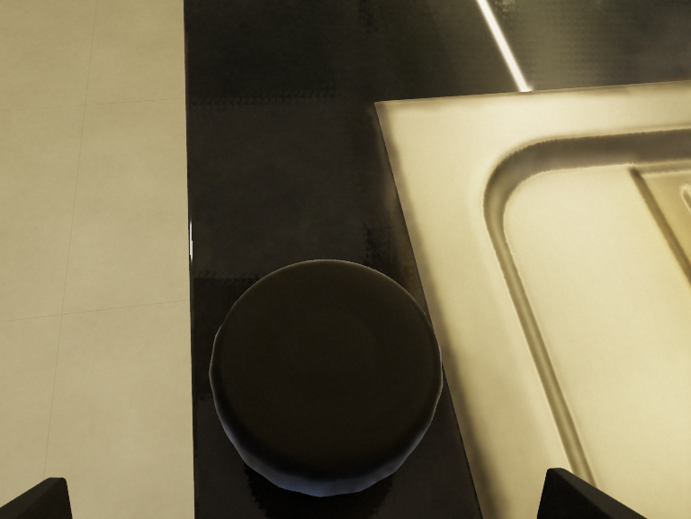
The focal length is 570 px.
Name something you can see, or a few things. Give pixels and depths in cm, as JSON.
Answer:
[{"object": "black cylinder", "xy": [309, 409], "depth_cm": 11.8}]

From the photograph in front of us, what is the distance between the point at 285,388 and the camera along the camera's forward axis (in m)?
0.120

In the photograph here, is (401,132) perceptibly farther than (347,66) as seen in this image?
No

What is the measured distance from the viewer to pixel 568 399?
184 millimetres

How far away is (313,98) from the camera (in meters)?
0.241

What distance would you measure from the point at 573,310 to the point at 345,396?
0.116 m

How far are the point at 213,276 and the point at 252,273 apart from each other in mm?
13

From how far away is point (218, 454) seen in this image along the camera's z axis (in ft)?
0.529

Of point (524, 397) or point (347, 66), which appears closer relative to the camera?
point (524, 397)

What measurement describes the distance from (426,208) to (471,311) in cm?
4.4

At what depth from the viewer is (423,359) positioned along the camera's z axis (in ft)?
0.408

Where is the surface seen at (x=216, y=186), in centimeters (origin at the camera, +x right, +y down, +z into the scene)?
(-4.8, -2.7, 21.3)

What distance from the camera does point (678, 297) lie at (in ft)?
0.680

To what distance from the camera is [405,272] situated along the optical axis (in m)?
0.197

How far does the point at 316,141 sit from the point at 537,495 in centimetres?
14.7

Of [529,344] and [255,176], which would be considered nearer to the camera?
[529,344]

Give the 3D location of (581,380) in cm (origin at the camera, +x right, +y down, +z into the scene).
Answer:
(7.8, 4.0, 18.8)

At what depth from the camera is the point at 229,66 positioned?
9.82 inches
